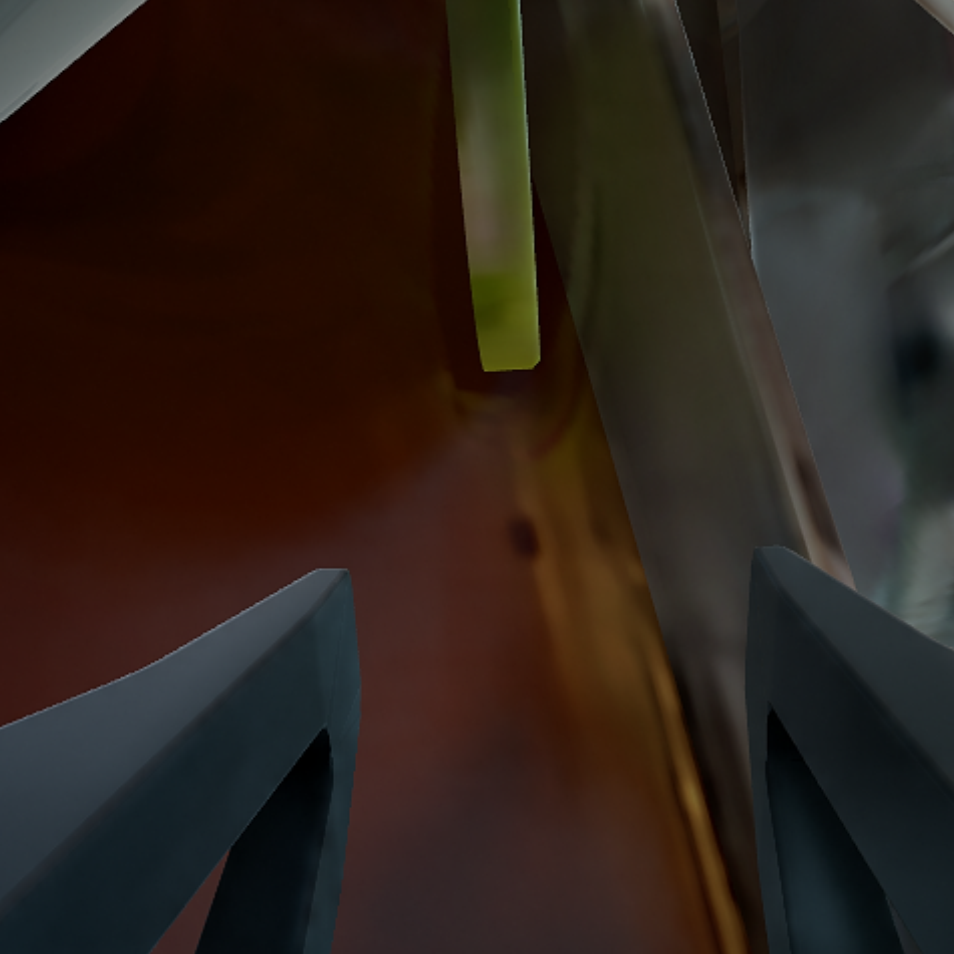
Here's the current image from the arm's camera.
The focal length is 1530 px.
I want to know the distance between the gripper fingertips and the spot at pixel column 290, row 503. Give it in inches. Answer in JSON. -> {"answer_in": 5.2}
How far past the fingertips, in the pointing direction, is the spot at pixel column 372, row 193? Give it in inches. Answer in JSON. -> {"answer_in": 7.2}
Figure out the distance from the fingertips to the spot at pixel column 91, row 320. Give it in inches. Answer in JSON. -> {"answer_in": 5.7}
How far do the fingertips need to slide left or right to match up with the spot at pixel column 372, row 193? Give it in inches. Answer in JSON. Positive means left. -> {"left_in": 1.6}
